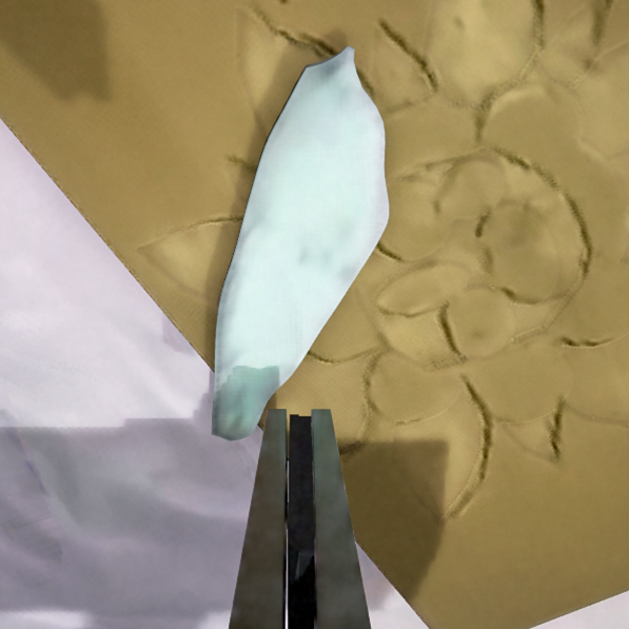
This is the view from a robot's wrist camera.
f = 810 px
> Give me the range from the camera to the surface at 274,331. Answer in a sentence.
Judging by eye, the surface at 274,331 is 0.246 m from the camera.
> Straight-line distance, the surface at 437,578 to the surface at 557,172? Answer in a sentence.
Going straight from the surface at 437,578 to the surface at 557,172 covers 0.156 m.
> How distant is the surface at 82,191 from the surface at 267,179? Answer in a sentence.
Taking depth into account, the surface at 267,179 and the surface at 82,191 are 0.053 m apart.
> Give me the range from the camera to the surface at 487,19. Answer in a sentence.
The surface at 487,19 has a depth from the camera of 0.213 m.
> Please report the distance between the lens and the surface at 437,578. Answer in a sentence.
The depth of the surface at 437,578 is 0.301 m.
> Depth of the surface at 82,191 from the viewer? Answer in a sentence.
The distance between the lens and the surface at 82,191 is 0.230 m.
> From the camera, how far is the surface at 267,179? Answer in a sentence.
The surface at 267,179 sits 0.224 m from the camera.
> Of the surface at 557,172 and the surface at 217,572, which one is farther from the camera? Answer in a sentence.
Between the surface at 217,572 and the surface at 557,172, the one lying at greater depth is the surface at 217,572.
